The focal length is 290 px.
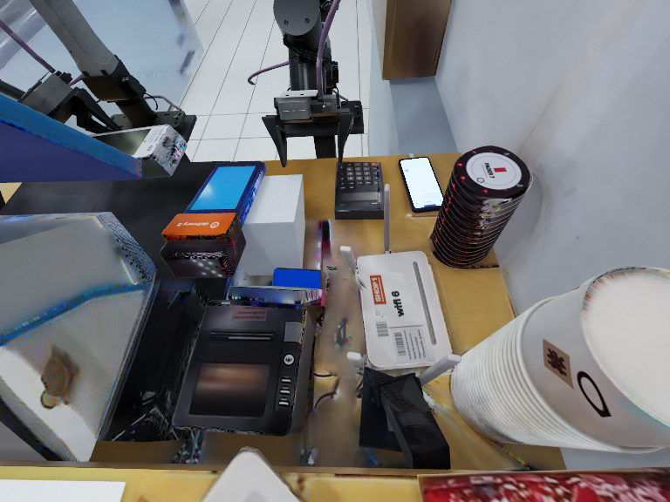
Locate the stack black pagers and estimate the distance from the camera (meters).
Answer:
(479,167), 0.406 meters

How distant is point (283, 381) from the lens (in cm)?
34.4

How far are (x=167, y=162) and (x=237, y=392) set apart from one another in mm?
340

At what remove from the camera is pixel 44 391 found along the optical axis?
0.913 ft

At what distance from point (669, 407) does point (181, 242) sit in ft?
1.42

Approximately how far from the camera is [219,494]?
0.21 meters

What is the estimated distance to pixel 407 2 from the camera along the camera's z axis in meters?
0.70

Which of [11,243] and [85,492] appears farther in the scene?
[11,243]

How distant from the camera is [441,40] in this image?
771 millimetres

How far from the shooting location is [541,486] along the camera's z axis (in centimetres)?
19.3

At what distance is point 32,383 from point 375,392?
360 mm

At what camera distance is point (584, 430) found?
8.51 inches

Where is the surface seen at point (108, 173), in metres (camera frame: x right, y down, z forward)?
(-0.206, -0.070, 0.266)

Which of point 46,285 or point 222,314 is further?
point 222,314

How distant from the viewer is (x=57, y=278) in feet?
0.95

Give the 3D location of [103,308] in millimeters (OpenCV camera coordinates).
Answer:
(-264, 65, 331)

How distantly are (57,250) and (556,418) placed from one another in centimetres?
47.1

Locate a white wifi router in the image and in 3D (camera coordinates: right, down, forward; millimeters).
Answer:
(393, 319), at (93, 108, 459)

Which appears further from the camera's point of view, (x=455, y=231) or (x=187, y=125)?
(x=187, y=125)

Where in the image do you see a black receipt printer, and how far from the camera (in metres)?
(253, 348), 0.367 metres
